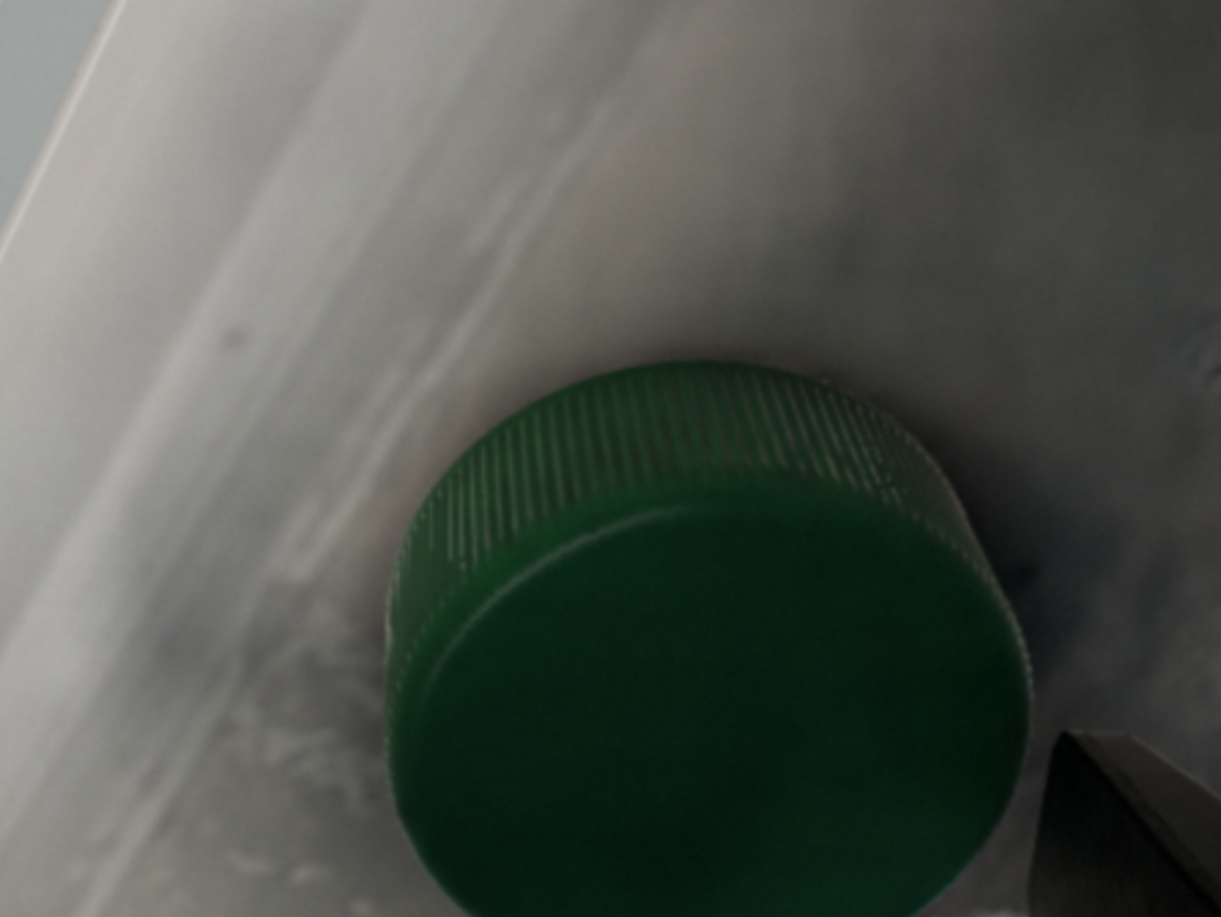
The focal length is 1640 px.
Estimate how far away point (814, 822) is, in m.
0.100
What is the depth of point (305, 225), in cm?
9.9
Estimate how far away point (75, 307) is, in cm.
10.2
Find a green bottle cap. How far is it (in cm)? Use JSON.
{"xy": [614, 614], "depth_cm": 9.3}
